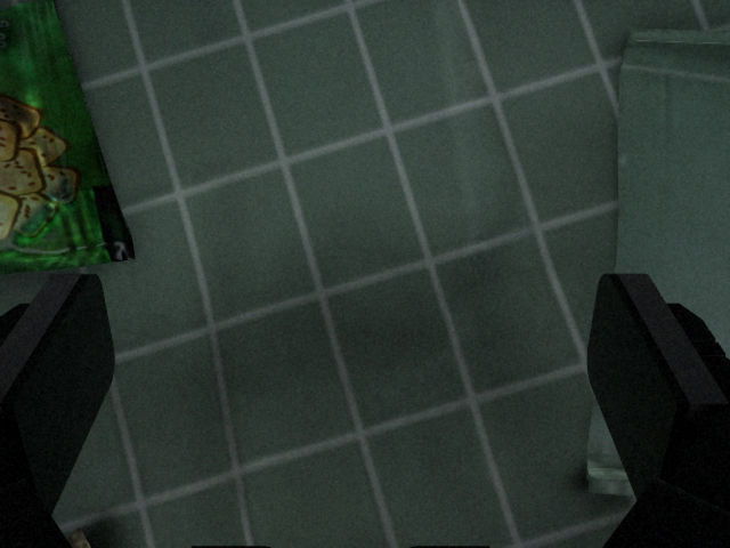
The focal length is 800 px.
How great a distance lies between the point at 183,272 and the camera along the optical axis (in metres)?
0.268

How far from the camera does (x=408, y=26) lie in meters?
0.278

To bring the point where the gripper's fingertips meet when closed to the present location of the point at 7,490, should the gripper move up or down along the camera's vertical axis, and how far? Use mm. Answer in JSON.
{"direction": "down", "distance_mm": 17}

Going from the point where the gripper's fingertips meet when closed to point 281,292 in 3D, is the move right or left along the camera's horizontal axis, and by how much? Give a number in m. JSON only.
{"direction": "left", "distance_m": 0.025}

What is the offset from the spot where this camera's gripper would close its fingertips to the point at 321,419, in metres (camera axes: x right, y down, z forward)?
(-0.012, 0.042, 0.114)

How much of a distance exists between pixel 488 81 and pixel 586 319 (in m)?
0.088

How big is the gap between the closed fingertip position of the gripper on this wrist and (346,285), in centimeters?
12.1

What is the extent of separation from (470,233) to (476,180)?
18 millimetres

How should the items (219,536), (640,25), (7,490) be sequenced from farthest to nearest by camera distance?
(640,25)
(219,536)
(7,490)

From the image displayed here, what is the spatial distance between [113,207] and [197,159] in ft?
0.107

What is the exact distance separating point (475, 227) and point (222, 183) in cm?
8.7

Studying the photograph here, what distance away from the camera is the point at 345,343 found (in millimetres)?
262

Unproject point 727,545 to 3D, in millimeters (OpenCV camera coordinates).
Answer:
(34, 25, 74)

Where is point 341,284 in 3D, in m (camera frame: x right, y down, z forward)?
(-0.008, 0.004, 0.265)

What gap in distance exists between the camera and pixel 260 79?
0.277 m

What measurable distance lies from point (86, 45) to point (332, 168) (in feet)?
0.325

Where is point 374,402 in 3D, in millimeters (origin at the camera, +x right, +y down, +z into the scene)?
(3, 42, 259)

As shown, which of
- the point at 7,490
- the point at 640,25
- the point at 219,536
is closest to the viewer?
the point at 7,490

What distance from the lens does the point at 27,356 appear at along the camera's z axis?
0.363 feet

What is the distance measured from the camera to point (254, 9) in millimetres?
281

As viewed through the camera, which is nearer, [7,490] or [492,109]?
[7,490]

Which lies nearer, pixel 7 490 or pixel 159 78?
pixel 7 490

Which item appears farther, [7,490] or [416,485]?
[416,485]

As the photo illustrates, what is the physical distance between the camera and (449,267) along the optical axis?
265mm

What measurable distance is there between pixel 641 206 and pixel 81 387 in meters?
0.197

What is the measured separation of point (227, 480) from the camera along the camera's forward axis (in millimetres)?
257

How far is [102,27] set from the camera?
28.2cm
